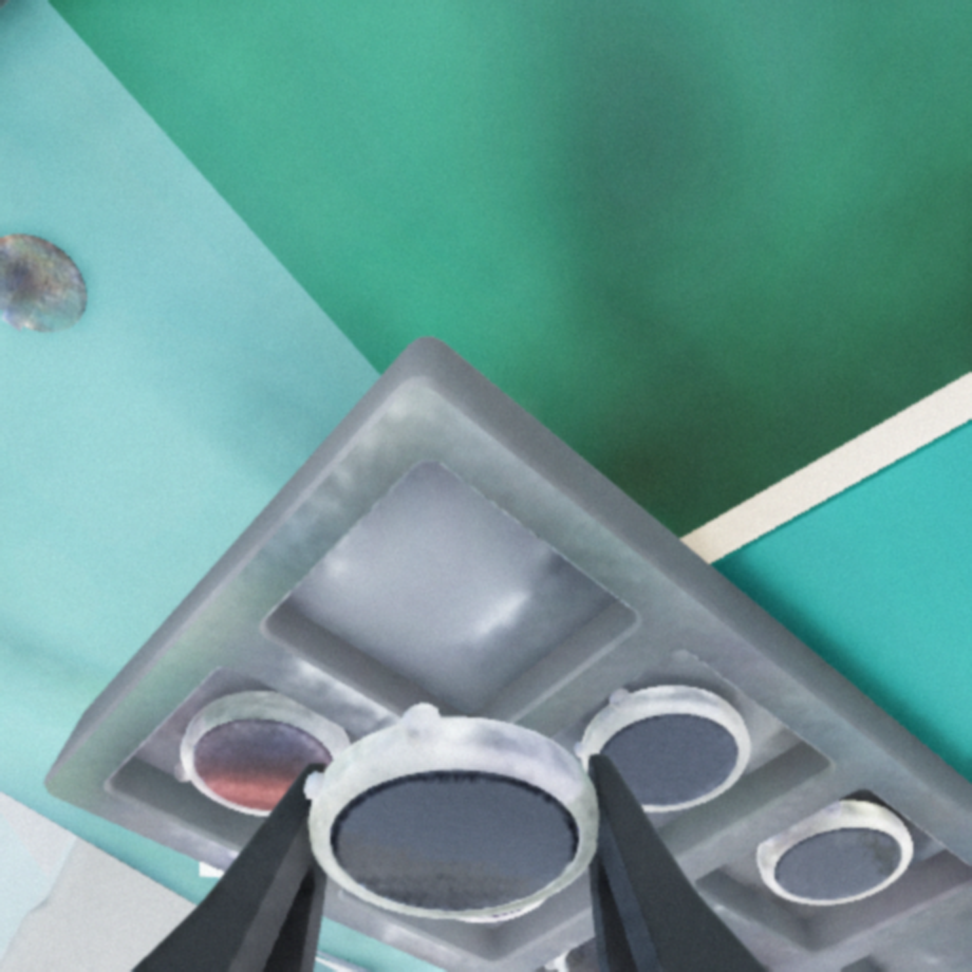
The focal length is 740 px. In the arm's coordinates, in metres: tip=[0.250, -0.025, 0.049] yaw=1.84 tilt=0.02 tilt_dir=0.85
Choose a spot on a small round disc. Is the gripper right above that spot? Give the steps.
Small round disc: pixel (40, 285)
Spot straight below the gripper: (463, 575)
Error right in the picture ≈ -0.165 m
Error up in the picture ≈ 0.029 m
Picture right, in the arm's axes = (cos(yaw), sin(yaw)) = (cos(1.84), sin(1.84)) = (-0.266, 0.964)
Picture up, in the arm's axes = (-sin(yaw), cos(yaw)) = (-0.964, -0.266)
Move = error right × picture right + error up × picture up = -0.165 × (-0.266, 0.964) + 0.029 × (-0.964, -0.266) = (0.016, -0.167) m
Goal = tip + move = (0.250, -0.025) + (0.016, -0.167) = (0.266, -0.192) m
Distance to move = √(0.016² + (-0.167)²) = 0.168 m
Lined up (within 0.02 m)? 0.168 ≥ 0.02, so no
